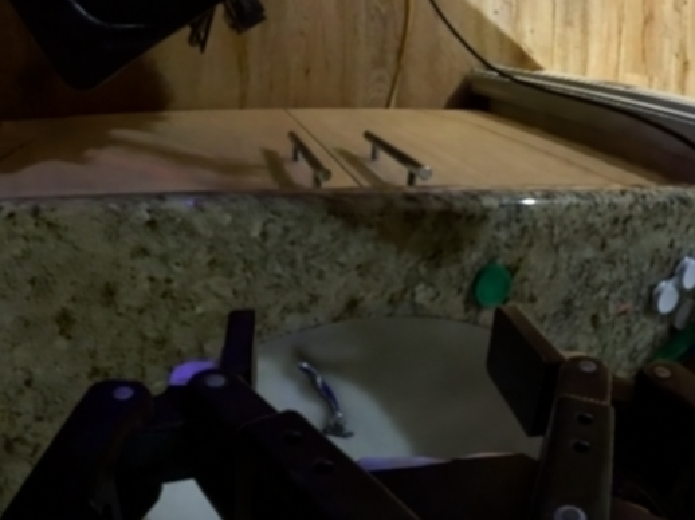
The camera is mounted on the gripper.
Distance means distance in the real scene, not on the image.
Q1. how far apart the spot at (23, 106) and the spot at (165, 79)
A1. 31.3 cm

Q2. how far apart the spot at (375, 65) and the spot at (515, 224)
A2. 84.2 cm

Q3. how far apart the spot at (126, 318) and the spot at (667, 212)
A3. 46.9 cm

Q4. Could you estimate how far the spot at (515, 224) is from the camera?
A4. 44.5 cm

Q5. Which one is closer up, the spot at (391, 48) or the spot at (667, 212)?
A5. The spot at (667, 212)

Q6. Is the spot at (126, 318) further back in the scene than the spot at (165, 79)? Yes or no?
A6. No

